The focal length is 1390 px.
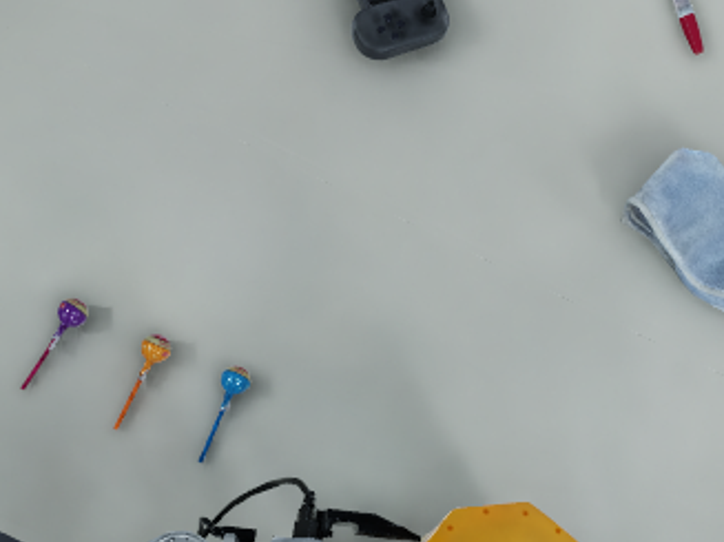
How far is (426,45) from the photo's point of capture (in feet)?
4.461

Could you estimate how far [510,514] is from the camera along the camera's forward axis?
1.054 meters

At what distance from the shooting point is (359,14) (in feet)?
4.405

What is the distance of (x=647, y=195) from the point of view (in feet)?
4.224

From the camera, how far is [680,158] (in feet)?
4.255

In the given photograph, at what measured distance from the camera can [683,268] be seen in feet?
4.256

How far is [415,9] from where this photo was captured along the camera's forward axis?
4.423 ft

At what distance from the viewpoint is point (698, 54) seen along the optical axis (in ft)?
4.561

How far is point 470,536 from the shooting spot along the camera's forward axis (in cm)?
104.1
